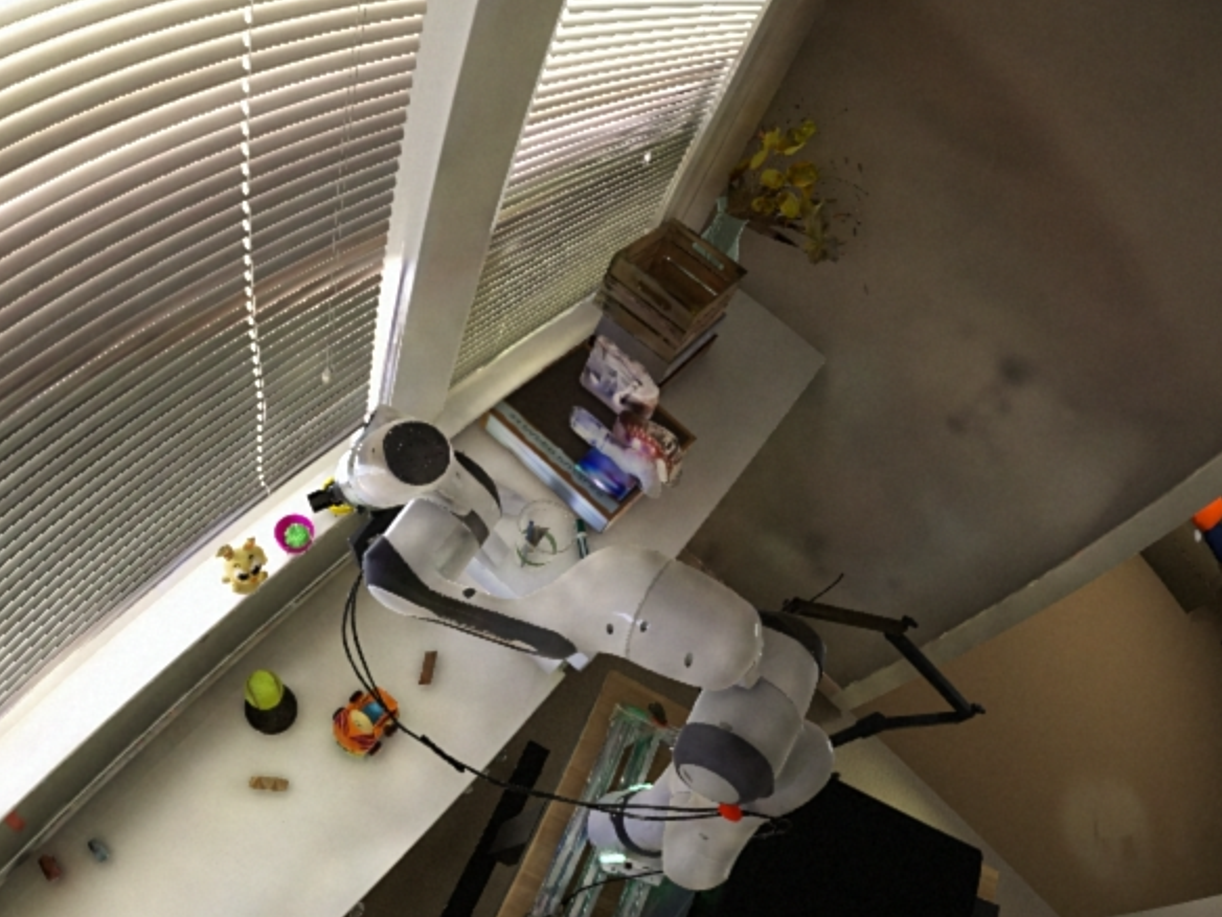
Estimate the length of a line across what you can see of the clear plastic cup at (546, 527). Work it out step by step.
Real size ≈ 10.2 cm
Edge pixels: (546, 500), (546, 565)
Apparent size = 565 - 500 = 65 px
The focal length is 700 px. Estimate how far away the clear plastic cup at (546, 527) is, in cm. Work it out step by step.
Distance = focal length * real size / apparent size = 700 * 10.2 / 65 = 109.8 cm
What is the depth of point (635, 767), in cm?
129.9
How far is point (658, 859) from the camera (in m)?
1.127
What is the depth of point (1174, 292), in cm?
93.0
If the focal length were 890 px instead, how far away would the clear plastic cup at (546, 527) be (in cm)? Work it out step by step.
Distance = focal length * real size / apparent size = 890 * 10.2 / 65 = 139.7 cm
